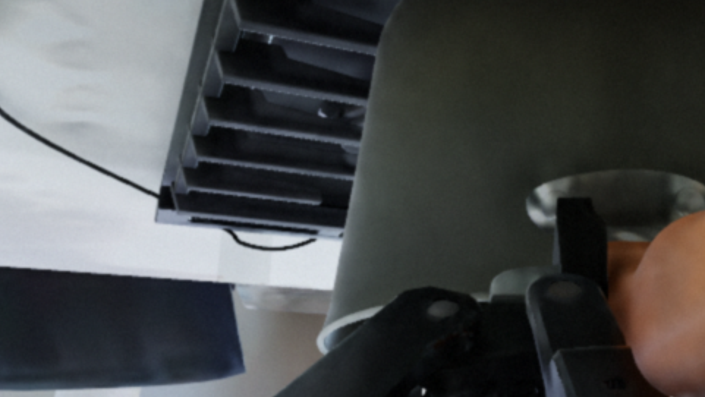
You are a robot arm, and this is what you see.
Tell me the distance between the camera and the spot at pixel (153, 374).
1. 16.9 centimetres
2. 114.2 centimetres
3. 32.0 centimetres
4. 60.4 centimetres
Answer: 2
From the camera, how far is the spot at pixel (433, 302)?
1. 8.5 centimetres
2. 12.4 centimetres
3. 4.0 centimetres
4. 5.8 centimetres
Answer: 2
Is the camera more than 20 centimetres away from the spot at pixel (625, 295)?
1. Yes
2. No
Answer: 2
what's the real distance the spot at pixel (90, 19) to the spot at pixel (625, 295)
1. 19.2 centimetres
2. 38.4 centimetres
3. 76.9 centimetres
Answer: 2
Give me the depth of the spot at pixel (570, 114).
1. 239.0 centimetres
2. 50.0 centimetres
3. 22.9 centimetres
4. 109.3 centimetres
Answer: 3
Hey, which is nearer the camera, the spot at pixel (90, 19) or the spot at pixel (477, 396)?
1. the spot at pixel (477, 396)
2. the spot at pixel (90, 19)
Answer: 1
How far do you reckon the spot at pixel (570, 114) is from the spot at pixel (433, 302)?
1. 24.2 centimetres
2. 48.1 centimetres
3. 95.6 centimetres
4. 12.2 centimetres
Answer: 4
